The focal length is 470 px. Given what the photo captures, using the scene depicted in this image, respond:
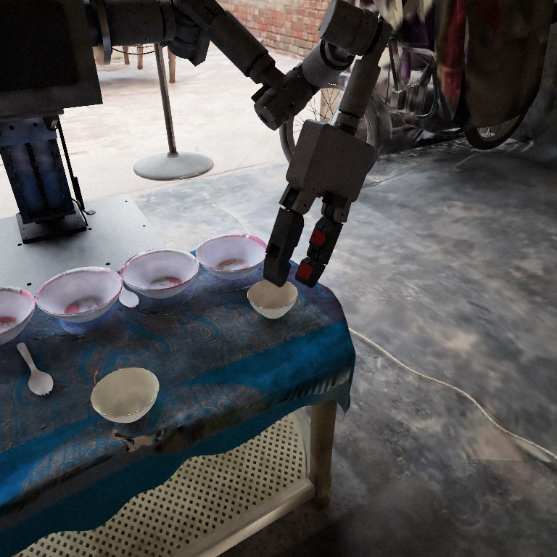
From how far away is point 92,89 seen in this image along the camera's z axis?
1.001 metres

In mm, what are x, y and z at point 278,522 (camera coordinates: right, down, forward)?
(1, 554, 1072)

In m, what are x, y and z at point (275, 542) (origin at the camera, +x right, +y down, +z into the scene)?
(-0.006, 0.579, 1.035)

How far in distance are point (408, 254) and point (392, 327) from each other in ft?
1.684

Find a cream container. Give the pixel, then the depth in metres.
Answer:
(107, 398), 0.720 metres

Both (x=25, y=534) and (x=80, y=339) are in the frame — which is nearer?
(x=25, y=534)

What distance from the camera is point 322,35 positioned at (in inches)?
31.09

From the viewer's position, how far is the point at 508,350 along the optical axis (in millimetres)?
1542

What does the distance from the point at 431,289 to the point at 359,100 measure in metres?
1.159

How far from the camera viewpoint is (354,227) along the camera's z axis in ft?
7.400

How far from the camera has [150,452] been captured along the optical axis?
69.3cm

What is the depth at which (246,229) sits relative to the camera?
222.9cm

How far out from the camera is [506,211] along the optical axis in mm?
2385

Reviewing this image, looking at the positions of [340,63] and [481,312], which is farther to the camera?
[481,312]

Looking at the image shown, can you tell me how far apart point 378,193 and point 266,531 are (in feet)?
6.331

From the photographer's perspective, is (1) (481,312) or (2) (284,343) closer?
(2) (284,343)

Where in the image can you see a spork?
(35, 384)

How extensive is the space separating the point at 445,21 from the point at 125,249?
177.6 cm

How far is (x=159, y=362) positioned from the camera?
0.820m
